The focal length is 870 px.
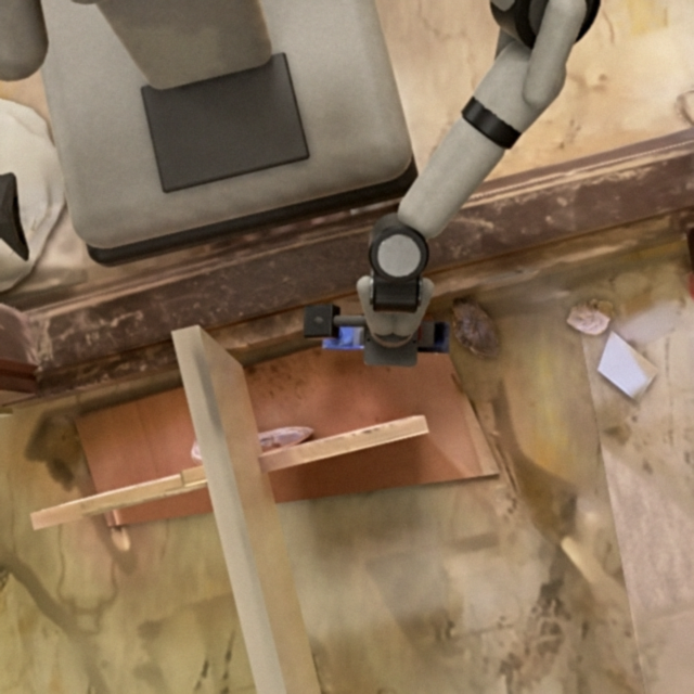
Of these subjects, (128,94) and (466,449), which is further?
(466,449)

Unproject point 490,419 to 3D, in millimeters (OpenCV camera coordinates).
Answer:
(213, 107, 1297)

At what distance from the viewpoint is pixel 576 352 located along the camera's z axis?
130.2 centimetres

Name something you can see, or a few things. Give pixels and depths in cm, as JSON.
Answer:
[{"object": "large flat board", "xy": [273, 646], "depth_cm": 58.7}, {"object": "white rectangular slab", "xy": [617, 362], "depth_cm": 127.4}]

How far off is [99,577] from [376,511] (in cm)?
42.3

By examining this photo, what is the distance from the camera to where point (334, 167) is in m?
1.151

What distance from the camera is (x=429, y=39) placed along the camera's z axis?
53.50 inches

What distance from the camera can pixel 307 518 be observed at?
1293 mm

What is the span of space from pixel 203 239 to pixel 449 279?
1.170 feet

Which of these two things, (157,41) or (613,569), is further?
(613,569)

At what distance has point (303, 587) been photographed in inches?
50.51

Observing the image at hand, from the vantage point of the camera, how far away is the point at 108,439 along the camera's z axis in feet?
4.255

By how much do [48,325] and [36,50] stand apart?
0.476 metres

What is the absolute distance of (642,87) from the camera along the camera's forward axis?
133.9 centimetres

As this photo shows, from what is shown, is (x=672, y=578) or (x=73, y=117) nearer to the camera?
(x=73, y=117)

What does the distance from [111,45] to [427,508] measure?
786mm

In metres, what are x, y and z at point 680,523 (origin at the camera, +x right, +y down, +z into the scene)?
(0.484, 0.256, 1.269)

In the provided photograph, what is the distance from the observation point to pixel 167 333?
124.1cm
